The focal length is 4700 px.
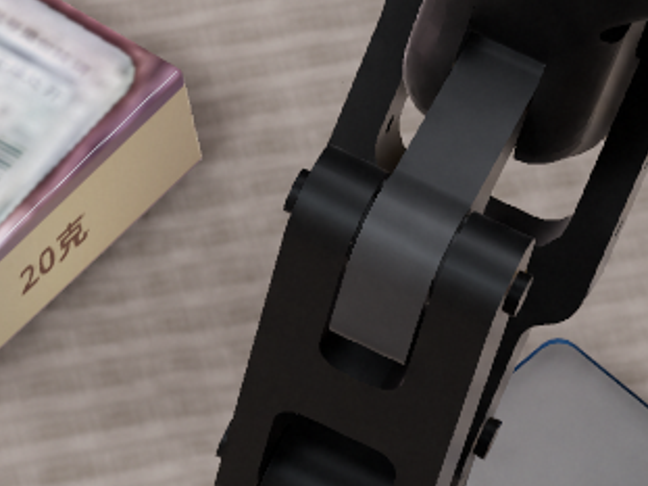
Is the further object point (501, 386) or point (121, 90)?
point (121, 90)

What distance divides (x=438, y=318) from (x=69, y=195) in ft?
0.75

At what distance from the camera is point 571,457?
0.71m

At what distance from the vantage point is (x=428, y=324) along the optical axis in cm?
49.6

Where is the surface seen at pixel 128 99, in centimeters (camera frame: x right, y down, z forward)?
(-3.0, -2.2, 72.3)

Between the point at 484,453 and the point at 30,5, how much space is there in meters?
0.21

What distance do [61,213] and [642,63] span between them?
0.679ft

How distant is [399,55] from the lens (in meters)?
0.53

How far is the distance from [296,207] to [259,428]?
38 mm

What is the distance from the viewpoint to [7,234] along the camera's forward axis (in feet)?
2.33

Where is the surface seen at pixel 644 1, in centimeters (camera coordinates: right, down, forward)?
(3.4, -2.5, 49.2)

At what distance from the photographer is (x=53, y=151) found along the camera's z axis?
718 mm

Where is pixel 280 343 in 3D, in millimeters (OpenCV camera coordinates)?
(-5, 11, 510)

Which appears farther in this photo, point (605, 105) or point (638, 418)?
point (638, 418)

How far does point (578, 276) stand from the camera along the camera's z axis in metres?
0.53

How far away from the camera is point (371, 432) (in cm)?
51.4

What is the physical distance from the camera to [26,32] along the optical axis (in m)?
0.73

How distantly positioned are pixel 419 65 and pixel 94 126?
21.5cm

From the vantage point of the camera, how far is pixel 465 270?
49.1 cm

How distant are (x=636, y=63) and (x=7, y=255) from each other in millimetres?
195

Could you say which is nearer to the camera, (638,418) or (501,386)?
(501,386)
